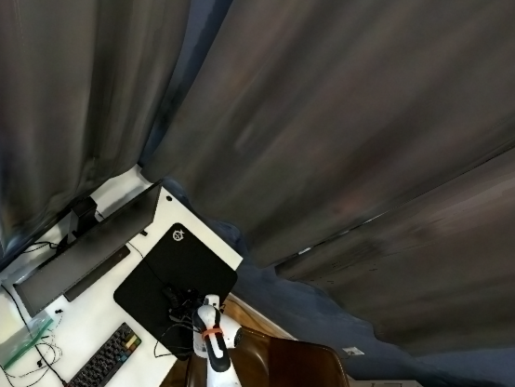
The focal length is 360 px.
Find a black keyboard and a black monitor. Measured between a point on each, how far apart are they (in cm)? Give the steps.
Black keyboard: pixel (113, 359), depth ≈ 135.6 cm
Black monitor: pixel (79, 273), depth ≈ 132.8 cm
Gap across the image ≈ 35.6 cm
Depth gap = 135.6 − 132.8 = 2.8 cm
Total distance = √(gap across the image² + depth gap²) = √(35.6² + 2.8²) = 35.7 cm
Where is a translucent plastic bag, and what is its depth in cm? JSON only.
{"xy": [22, 340], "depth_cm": 128.7}
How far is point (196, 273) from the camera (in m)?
1.650
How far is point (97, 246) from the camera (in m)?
1.289
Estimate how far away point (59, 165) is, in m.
0.941
